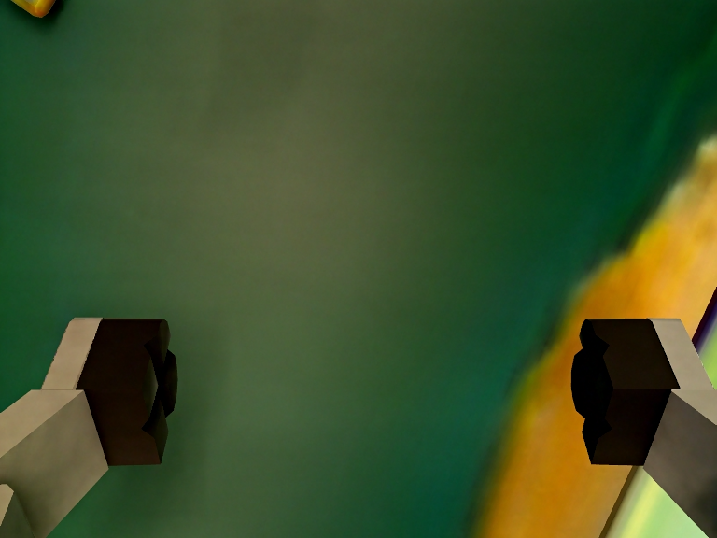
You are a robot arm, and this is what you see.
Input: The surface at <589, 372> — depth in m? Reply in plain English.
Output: 0.129 metres from the camera.
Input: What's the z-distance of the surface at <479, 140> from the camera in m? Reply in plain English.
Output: Depth: 0.168 metres.
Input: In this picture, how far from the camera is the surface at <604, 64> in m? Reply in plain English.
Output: 0.163 metres.
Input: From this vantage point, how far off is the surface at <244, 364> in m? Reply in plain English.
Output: That's 0.182 metres.
